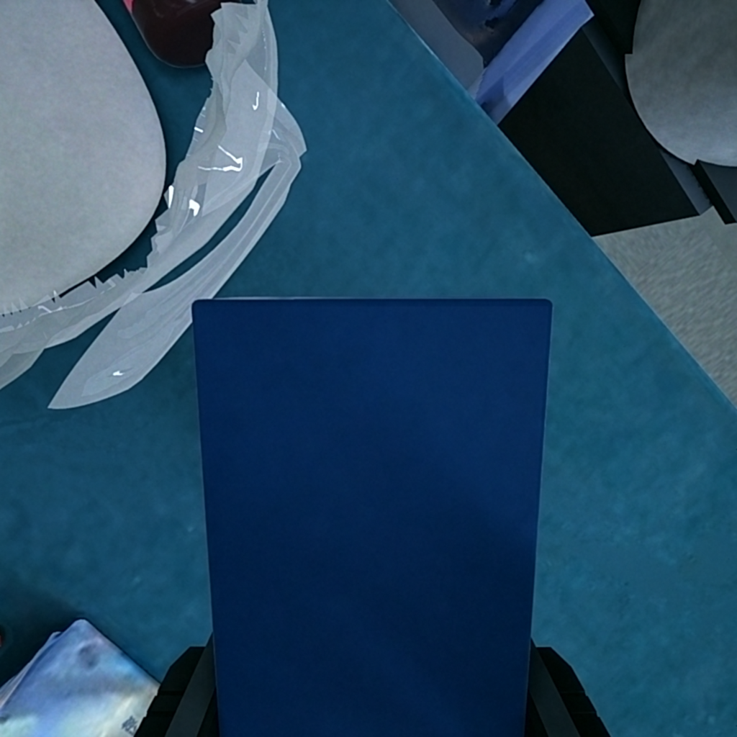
Okay, point <715, 173> versus the blue block at <333, 605>: which one's closer to the camera? Return JSON. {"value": "blue block at <333, 605>"}
Which is nearer to us in this shot, the translucent plastic bag at <247, 75> or point <234, 532>? Return JSON. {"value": "point <234, 532>"}
If you measured straight from the blue block at <333, 605> to the translucent plastic bag at <247, 75> with a ruler, what would you get in millimetres? Return JSON. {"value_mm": 259}
Distance of point <148, 179> from camera < 100mm? Return JSON. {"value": false}
